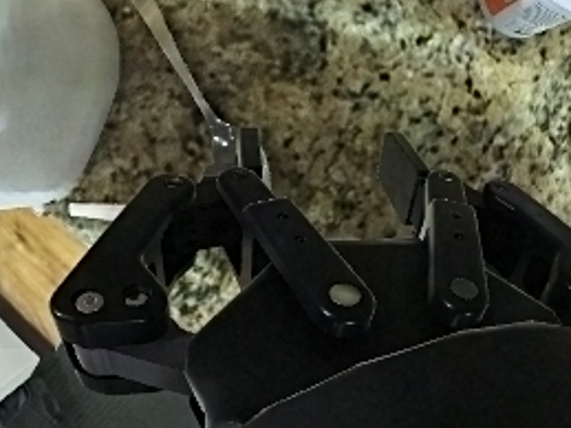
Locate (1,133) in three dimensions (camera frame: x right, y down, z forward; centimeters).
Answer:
(-13.7, -3.7, 17.4)

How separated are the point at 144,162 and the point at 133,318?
0.728 ft

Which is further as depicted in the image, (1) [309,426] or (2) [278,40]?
(2) [278,40]

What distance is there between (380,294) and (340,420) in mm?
48

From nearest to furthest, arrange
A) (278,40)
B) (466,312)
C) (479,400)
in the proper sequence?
(479,400)
(466,312)
(278,40)

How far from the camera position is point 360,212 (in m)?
0.270

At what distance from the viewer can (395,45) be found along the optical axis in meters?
0.244

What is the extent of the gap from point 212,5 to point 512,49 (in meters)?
0.196

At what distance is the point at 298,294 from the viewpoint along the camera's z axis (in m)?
0.084

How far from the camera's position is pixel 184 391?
8.0 cm

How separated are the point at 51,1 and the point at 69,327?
19.4 cm

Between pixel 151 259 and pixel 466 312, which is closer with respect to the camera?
pixel 466 312

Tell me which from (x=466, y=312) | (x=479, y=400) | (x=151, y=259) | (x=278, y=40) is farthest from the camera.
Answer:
(x=278, y=40)

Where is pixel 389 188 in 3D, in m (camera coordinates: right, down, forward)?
(0.040, -0.009, 0.165)

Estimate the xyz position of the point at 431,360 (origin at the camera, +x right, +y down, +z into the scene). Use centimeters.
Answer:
(1.6, 1.6, 4.5)

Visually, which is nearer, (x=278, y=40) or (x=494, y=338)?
(x=494, y=338)

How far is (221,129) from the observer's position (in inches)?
10.23

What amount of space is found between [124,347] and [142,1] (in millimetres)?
250

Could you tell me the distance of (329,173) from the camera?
26.7 cm

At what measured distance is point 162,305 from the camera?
0.079 metres

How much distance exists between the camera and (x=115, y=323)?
74 millimetres

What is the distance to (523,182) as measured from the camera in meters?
0.253

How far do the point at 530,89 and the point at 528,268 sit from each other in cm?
17.6
